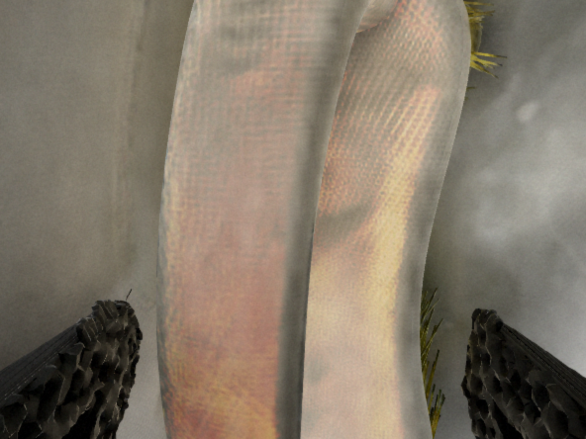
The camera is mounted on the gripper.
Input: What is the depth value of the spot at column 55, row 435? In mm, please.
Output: The spot at column 55, row 435 sits about 68 mm away.
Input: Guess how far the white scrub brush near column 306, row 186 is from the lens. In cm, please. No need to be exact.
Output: Around 7 cm.
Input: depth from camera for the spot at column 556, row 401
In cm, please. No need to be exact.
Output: That's 7 cm.
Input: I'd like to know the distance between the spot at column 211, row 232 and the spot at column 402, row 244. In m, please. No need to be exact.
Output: Roughly 0.04 m in a straight line.
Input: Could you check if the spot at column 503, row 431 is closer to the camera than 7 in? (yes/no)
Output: yes
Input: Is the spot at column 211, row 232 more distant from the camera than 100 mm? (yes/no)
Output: no
